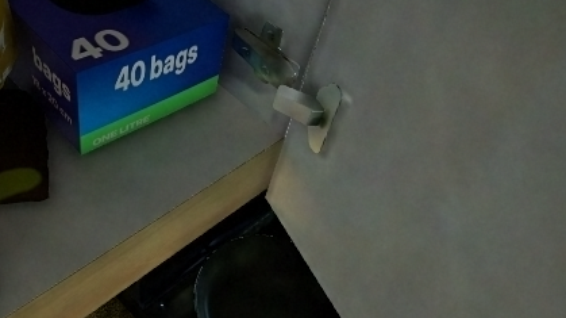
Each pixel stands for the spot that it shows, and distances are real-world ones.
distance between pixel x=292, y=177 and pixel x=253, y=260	63.7 centimeters
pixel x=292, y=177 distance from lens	44.9 centimeters
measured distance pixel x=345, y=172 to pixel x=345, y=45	8.8 centimeters
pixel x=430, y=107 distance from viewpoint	30.2 centimeters
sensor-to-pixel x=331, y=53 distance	36.6 centimeters
